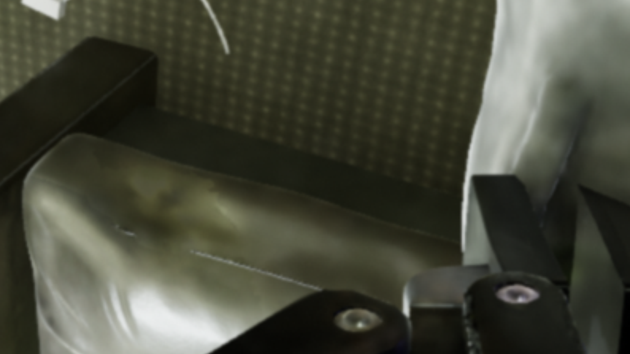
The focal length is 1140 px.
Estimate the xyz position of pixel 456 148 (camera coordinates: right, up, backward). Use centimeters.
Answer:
(18.4, 3.7, -148.5)

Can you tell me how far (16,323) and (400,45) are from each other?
58.4cm

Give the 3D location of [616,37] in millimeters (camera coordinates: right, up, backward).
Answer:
(41, 19, -156)

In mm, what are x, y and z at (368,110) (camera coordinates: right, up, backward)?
(71, 88, -1503)

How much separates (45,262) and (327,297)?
1.17 m

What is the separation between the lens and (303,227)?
1178mm

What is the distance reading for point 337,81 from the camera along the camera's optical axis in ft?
4.92

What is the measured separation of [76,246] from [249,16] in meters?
0.43

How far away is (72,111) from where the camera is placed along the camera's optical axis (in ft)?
4.49

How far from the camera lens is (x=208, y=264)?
1.17 metres

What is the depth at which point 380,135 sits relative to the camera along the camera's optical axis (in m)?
1.52

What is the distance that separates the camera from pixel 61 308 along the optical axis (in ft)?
4.12

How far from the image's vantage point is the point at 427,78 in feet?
4.76

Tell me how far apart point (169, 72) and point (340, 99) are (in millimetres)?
251

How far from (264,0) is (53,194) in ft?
1.38

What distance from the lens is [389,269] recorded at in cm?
115.9

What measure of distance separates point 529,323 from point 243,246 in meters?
1.06

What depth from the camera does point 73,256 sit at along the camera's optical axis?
1.23 metres
